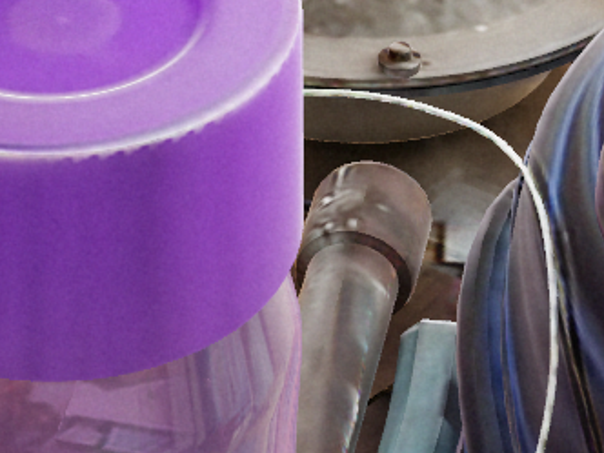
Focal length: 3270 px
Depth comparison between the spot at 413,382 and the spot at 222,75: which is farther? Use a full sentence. In this photo, of the spot at 413,382 and the spot at 222,75, the more distant one is the spot at 413,382.
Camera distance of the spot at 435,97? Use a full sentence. Looking through the camera, the spot at 435,97 is about 33.6 inches away.
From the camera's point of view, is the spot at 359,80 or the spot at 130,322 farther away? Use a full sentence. Ranking the spot at 130,322 and the spot at 359,80 by depth, the farther comes out as the spot at 359,80.
